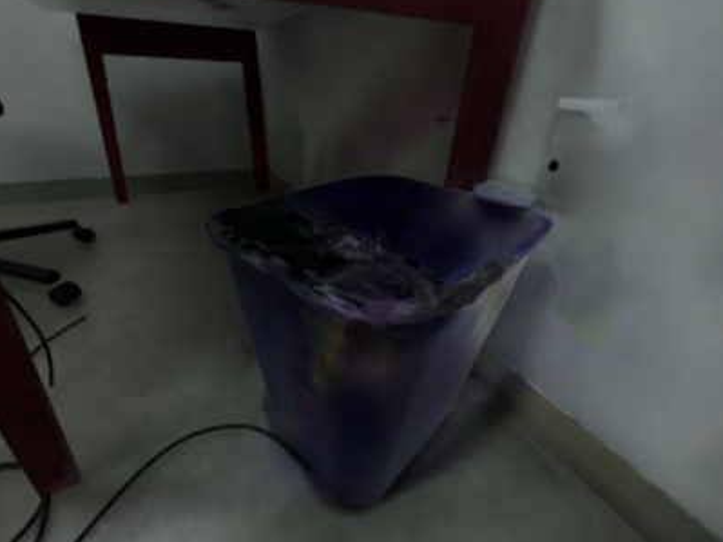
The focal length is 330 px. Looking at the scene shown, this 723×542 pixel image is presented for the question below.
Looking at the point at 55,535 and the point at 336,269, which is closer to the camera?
the point at 336,269

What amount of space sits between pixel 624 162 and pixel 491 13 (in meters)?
0.25

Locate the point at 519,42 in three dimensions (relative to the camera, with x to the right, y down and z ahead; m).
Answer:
(0.212, -0.311, 0.495)

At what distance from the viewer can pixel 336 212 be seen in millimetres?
570

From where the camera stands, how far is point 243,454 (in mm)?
515

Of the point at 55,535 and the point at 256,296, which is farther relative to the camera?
the point at 55,535

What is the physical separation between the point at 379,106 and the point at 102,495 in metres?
0.97

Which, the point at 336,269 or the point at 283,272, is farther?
the point at 336,269

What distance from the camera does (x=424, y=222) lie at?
0.59 meters

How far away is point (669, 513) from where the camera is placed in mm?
430

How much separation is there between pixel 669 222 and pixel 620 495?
39.2cm

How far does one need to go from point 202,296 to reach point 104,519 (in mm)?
578

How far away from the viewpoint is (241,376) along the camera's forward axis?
66.3 centimetres

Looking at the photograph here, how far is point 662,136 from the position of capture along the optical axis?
0.41 m

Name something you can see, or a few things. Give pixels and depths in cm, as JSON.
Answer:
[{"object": "bin", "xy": [370, 341], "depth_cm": 25.7}]

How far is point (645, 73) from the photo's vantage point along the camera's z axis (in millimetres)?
412

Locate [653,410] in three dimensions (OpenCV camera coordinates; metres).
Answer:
(0.382, 0.188, 0.448)

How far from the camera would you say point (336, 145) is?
1.13 meters
